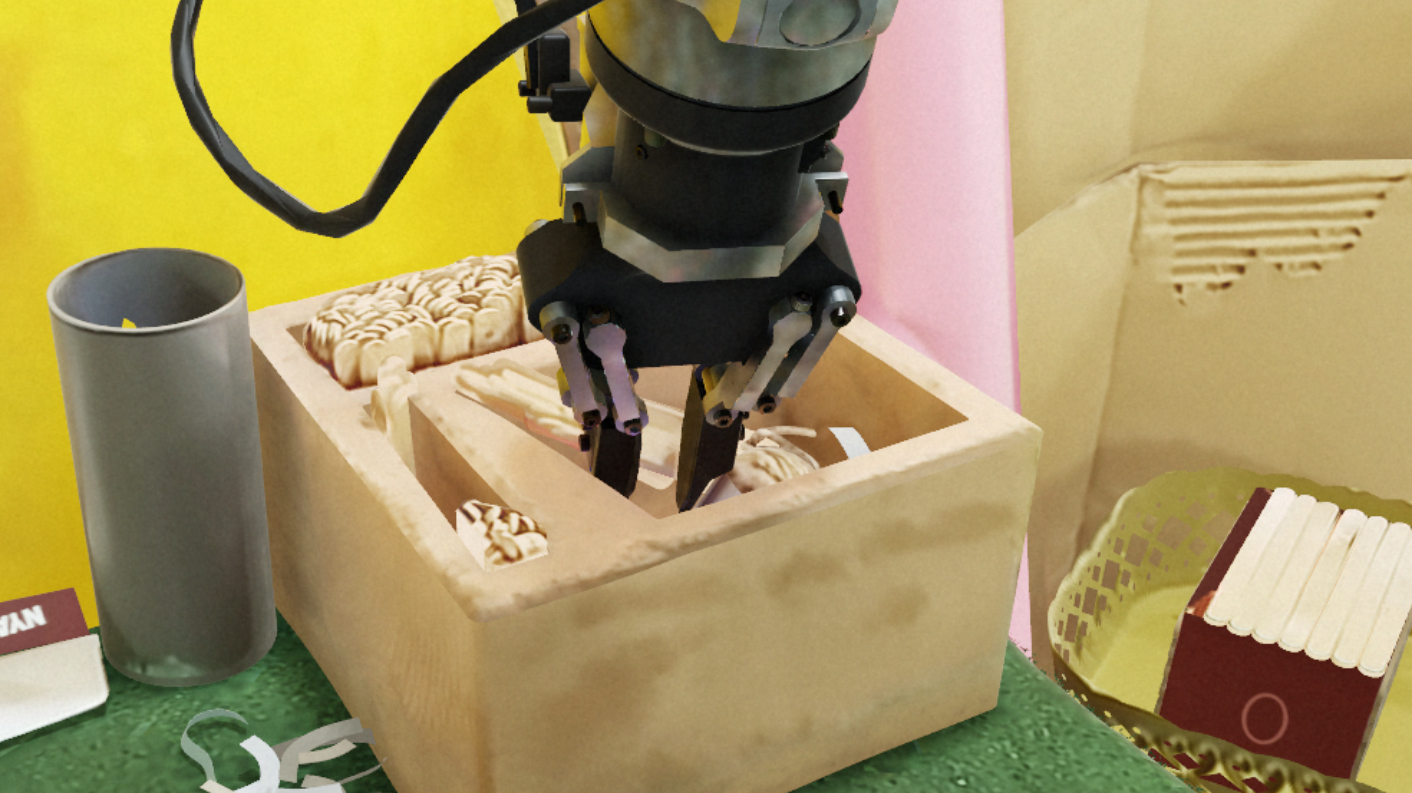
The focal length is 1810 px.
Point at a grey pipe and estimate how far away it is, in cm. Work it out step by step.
Pixel: (118, 385)
Edge pixels: (139, 248), (206, 683)
Span in pixels = √((206 - 139)² + (683 - 248)²) = 440 px
Real span ≈ 14.4 cm
Distance = focal length × real span / span in pixels = 1810 × 14.4 / 440 = 59.2 cm
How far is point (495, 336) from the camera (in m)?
0.592
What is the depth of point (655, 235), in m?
0.453
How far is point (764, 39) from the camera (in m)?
0.365
